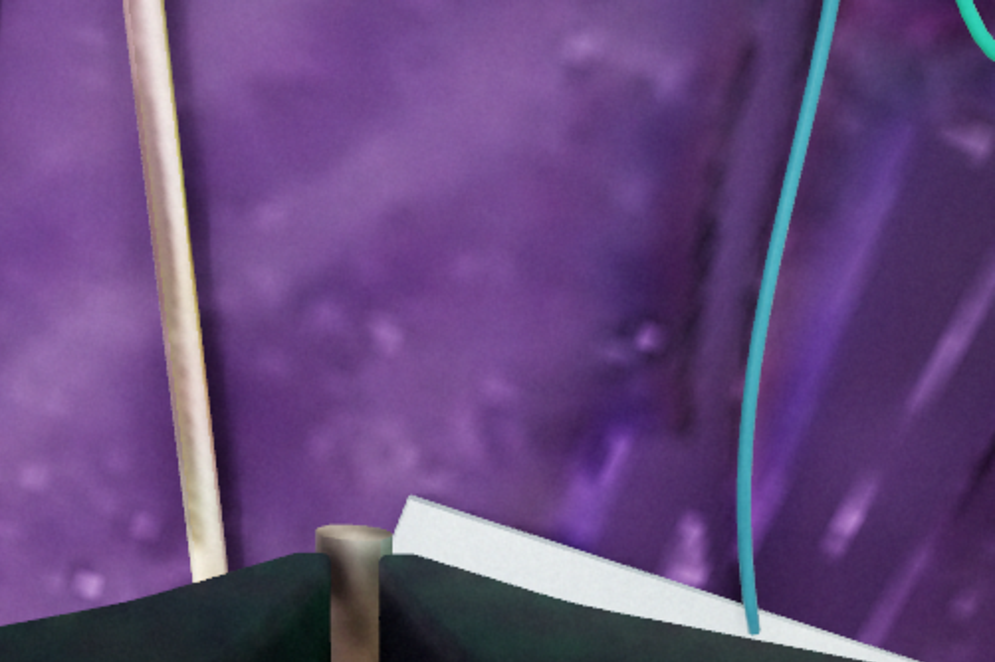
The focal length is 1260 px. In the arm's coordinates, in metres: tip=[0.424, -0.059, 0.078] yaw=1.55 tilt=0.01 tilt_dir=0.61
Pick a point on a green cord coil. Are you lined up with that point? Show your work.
Green cord coil: at (772, 280)
Going straight down, the gripper lands at: (355, 409)
Offset right in the picture ≈ 0.042 m
Offset up in the picture ≈ 0.015 m
Picture right, in the arm's axes = (cos(yaw), sin(yaw)) = (cos(1.55), sin(1.55)) = (0.021, 1.000)
Picture up, in the arm's axes = (-sin(yaw), cos(yaw)) = (-1.000, 0.021)
Move = offset right × picture right + offset up × picture up = 0.042 × (0.021, 1.000) + 0.015 × (-1.000, 0.021) = (-0.014, 0.042) m
New position = tip + move = (0.424, -0.059) + (-0.014, 0.042) = (0.410, -0.017) m
Distance to move = √((-0.014)² + 0.042²) = 0.044 m
Lined up (within 0.02 m)? 0.044 ≥ 0.02, so no
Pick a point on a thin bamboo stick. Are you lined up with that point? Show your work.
Thin bamboo stick: at (161, 220)
Going straight down, the gripper lands at: (355, 409)
Offset right in the picture ≈ -0.018 m
Offset up in the picture ≈ 0.021 m
Picture right, in the arm's axes = (cos(yaw), sin(yaw)) = (cos(1.55), sin(1.55)) = (0.021, 1.000)
Picture up, in the arm's axes = (-sin(yaw), cos(yaw)) = (-1.000, 0.021)
Move = offset right × picture right + offset up × picture up = -0.018 × (0.021, 1.000) + 0.021 × (-1.000, 0.021) = (-0.021, -0.018) m
New position = tip + move = (0.424, -0.059) + (-0.021, -0.018) = (0.403, -0.077) m
Distance to move = √((-0.021)² + (-0.018)²) = 0.028 m
Lined up (within 0.02 m)? 0.028 ≥ 0.02, so no
